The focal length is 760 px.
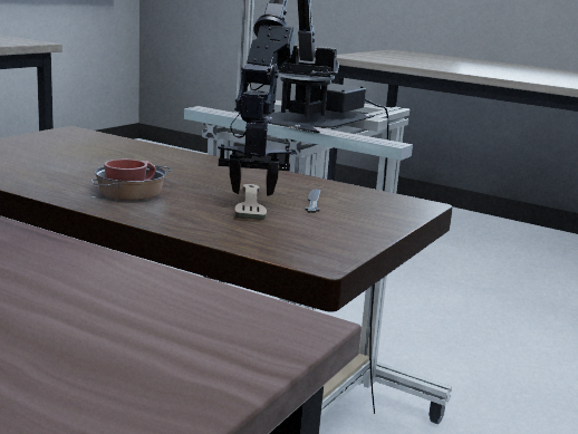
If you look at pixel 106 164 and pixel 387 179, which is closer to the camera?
pixel 106 164

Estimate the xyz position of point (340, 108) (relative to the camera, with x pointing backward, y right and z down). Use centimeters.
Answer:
(-143.6, 9.8, -20.3)

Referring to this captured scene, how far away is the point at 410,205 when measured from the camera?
114.0cm

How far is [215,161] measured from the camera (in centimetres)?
132.5

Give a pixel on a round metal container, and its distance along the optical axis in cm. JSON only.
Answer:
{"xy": [118, 186], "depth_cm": 105.4}

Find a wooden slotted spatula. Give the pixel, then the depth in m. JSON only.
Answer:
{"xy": [253, 213], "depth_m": 1.021}

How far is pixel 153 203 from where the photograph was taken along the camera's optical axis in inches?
41.88

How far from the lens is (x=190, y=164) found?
1.29 m

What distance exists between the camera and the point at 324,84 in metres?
1.37

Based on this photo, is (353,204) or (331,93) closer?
(353,204)

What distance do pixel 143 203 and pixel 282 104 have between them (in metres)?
0.43

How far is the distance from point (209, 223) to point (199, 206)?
0.243ft

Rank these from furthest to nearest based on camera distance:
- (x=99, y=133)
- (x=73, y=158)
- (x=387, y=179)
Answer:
(x=387, y=179)
(x=99, y=133)
(x=73, y=158)

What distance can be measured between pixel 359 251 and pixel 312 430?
12.71 inches

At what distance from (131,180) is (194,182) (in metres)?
0.14

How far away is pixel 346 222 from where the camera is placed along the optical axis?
1.04 m

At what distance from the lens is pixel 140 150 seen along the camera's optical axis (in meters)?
1.37

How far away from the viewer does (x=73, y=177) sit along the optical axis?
45.73 inches

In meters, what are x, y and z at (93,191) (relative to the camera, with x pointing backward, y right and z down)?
(-1.101, -0.281, -0.037)
